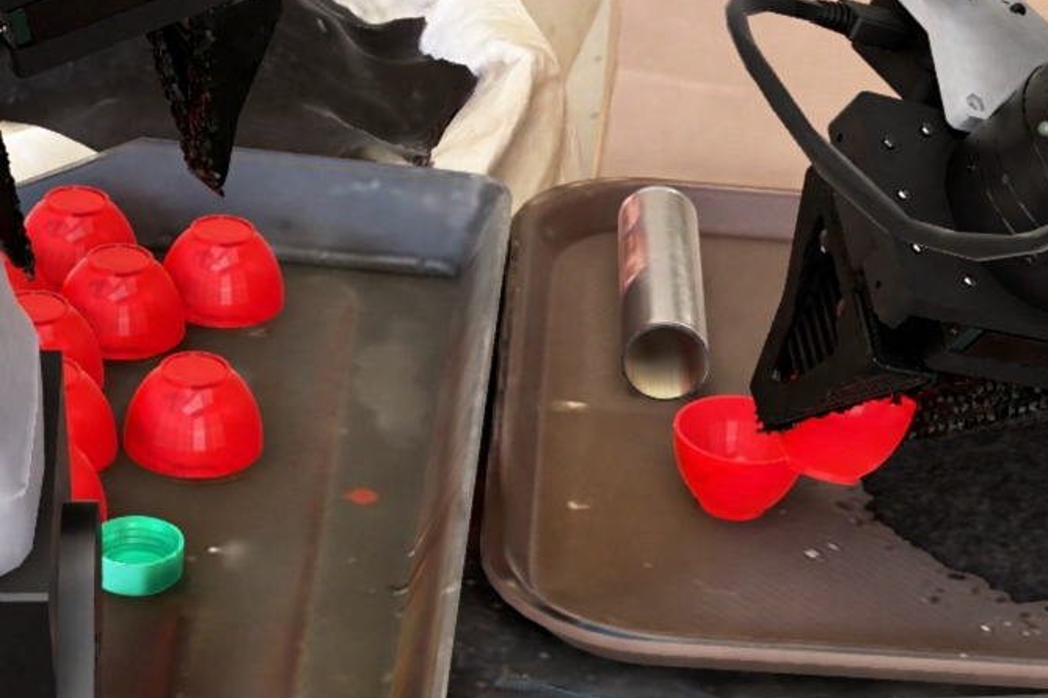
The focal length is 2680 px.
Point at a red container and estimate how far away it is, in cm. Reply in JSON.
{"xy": [209, 275], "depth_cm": 87.9}
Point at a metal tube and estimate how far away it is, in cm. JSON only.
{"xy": [661, 229], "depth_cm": 92.4}
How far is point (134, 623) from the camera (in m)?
0.731
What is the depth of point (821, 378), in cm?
71.1
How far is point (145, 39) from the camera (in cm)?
105.3
